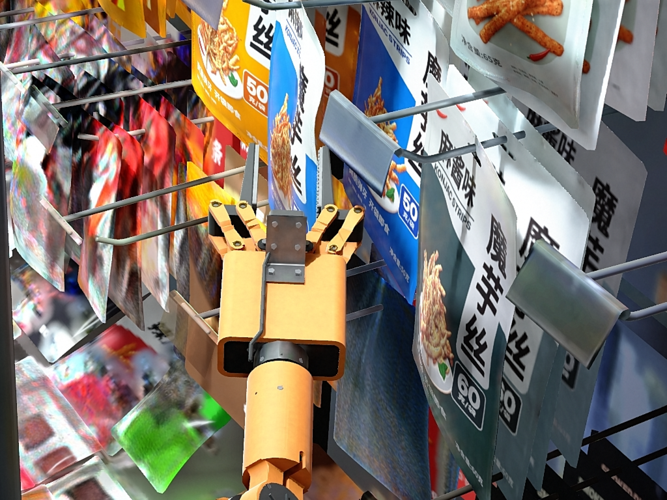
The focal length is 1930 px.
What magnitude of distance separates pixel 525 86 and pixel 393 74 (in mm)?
357

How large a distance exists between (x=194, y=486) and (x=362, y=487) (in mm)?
211

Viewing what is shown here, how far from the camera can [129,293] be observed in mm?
2029

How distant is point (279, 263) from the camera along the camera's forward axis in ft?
4.30

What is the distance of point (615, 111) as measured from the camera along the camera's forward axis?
1.42 metres

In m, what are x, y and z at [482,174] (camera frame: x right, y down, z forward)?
(0.104, -0.053, 1.353)

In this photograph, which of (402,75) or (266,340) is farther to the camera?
(402,75)

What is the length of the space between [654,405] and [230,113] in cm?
46.8

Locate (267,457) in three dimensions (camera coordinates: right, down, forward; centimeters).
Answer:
(-4.1, 12.8, 119.4)

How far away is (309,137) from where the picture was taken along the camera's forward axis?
4.827ft

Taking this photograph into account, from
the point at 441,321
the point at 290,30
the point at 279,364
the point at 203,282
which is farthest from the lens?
the point at 203,282

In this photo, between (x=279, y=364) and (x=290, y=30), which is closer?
(x=279, y=364)

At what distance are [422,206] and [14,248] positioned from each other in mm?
1312

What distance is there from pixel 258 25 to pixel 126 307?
0.46m

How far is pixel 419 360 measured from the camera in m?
1.54

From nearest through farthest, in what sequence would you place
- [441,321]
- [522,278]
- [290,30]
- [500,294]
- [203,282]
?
[522,278], [500,294], [441,321], [290,30], [203,282]

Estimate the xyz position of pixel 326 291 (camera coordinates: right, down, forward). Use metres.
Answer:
(-0.005, 0.028, 1.298)

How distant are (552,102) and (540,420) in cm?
29.6

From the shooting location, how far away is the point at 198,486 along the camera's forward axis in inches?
90.89

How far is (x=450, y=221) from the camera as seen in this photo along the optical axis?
141.9cm

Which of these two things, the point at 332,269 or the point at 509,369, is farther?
the point at 509,369

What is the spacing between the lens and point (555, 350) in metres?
1.37

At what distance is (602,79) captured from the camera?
1.21 metres
